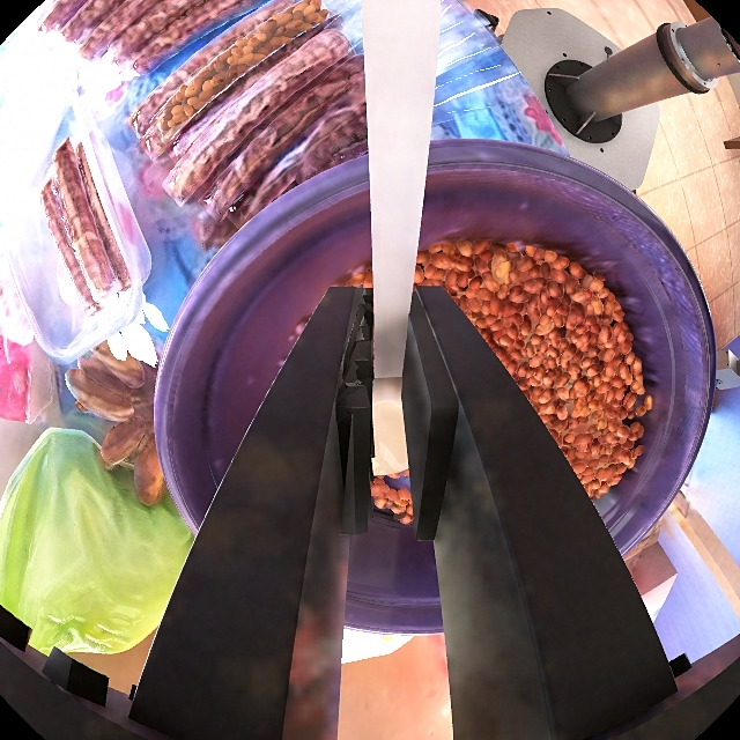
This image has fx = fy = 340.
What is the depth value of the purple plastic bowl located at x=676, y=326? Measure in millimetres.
136
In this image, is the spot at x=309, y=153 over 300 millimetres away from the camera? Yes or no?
No.
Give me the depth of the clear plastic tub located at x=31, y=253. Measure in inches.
6.8
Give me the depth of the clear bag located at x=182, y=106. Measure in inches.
5.3
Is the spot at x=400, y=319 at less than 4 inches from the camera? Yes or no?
Yes.
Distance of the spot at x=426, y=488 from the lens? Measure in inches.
1.7
